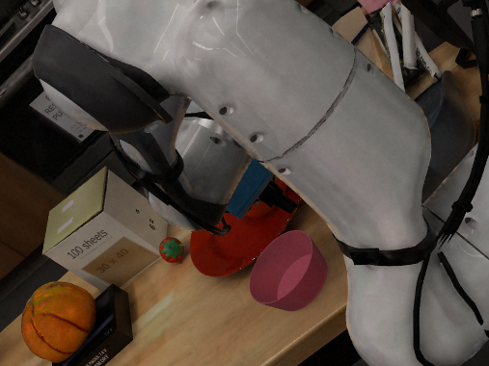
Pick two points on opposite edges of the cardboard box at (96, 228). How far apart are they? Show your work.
Physical size ~ 19.3 cm
Edge pixels: (68, 196), (137, 275)
Size in pixels = sqrt((137 - 68)**2 + (275 - 196)**2) = 105 px
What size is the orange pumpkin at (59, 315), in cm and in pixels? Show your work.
Physical size ~ 13.7 cm
Edge pixels: (39, 357), (75, 285)
Size in pixels = sqrt((75 - 39)**2 + (357 - 285)**2) = 80 px
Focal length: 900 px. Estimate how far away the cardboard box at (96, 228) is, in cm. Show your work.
Distance = focal length * physical size / size in pixels = 900 * 19.3 / 105 = 165.4 cm
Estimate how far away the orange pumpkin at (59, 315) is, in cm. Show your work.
Distance = focal length * physical size / size in pixels = 900 * 13.7 / 80 = 154.1 cm
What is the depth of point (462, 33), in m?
1.114
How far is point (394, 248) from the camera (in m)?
0.666
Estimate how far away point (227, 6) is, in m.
0.602
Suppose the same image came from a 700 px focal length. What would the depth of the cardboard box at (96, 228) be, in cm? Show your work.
Distance = focal length * physical size / size in pixels = 700 * 19.3 / 105 = 128.7 cm
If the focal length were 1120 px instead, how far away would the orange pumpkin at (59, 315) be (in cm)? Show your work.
Distance = focal length * physical size / size in pixels = 1120 * 13.7 / 80 = 191.8 cm
